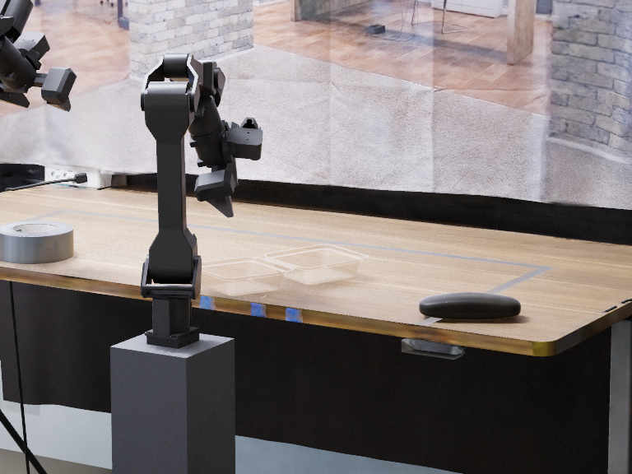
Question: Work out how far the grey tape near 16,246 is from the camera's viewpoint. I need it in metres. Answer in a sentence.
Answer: The z-distance from the camera to the grey tape near 16,246 is 4.52 metres.

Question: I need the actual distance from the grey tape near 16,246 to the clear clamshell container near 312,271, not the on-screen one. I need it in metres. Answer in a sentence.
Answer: The real-world distance between the grey tape near 16,246 and the clear clamshell container near 312,271 is approximately 0.56 metres.

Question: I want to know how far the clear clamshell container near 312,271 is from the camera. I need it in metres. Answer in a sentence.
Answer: Along the camera's viewing axis, the clear clamshell container near 312,271 is 4.34 metres out.

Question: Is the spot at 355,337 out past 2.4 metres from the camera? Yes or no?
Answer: yes

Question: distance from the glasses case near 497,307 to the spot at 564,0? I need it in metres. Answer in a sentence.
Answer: The actual distance between the glasses case near 497,307 and the spot at 564,0 is close to 0.78 metres.

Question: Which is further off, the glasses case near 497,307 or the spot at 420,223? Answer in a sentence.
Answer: Of the glasses case near 497,307 and the spot at 420,223, the one farther from the camera is the spot at 420,223.

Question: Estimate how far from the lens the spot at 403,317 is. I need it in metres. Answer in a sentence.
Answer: The camera is separated from the spot at 403,317 by 4.14 metres.

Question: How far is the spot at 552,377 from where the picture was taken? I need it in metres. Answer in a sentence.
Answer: The spot at 552,377 appears at a camera distance of 4.85 metres.

